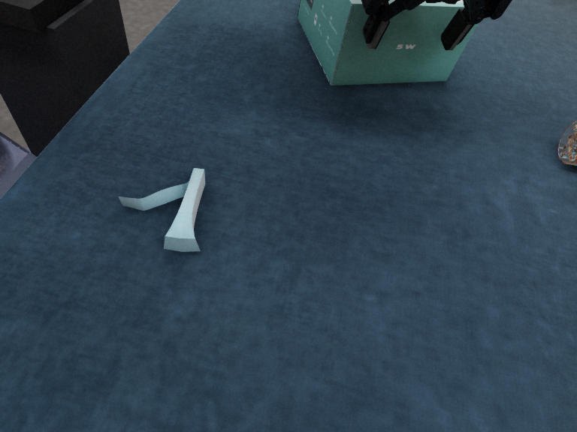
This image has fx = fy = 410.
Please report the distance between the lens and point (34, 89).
58.9 centimetres
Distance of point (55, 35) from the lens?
50.4 centimetres
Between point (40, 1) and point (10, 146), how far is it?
19.9 centimetres
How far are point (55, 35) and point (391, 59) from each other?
41.1 centimetres
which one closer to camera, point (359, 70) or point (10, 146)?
point (359, 70)
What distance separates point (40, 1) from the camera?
48.1 centimetres
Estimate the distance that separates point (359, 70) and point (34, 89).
46.4 centimetres
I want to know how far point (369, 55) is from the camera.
46.7 centimetres
